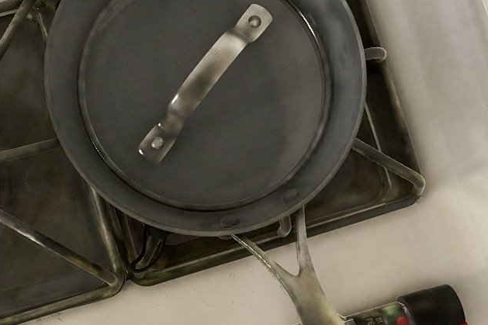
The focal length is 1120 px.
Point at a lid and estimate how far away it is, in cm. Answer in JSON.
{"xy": [192, 115], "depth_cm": 72.5}
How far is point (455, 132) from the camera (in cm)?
80.8
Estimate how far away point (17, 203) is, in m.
0.80
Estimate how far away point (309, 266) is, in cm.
69.2
